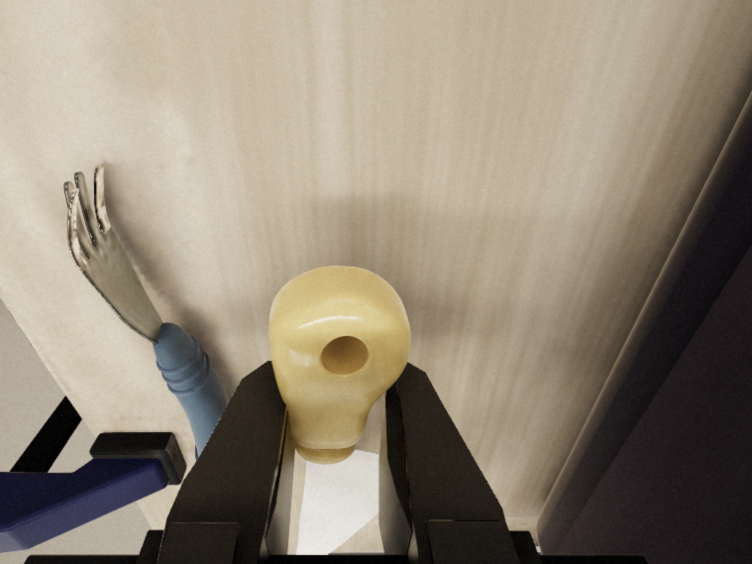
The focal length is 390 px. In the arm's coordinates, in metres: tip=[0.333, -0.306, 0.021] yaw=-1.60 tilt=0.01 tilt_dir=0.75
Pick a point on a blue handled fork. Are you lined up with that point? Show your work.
Blue handled fork: pixel (118, 275)
Spot straight below the gripper: (336, 308)
Gap right in the image ≈ -0.060 m
Gap up in the image ≈ 0.020 m
Image right, in the arm's axes = (cos(yaw), sin(yaw)) = (cos(-1.60), sin(-1.60)) = (-0.029, -1.000)
Image up, in the arm's axes = (-sin(yaw), cos(yaw)) = (1.000, -0.029)
Move = gap right · image right + gap up · image up = -0.060 · (-0.029, -1.000) + 0.020 · (1.000, -0.029) = (0.022, 0.059) m
Goal = tip + move = (0.333, -0.306) + (0.022, 0.059) = (0.355, -0.247) m
Distance to move = √(0.022² + 0.059²) = 0.063 m
Lined up (within 0.02 m)? 0.063 ≥ 0.02, so no
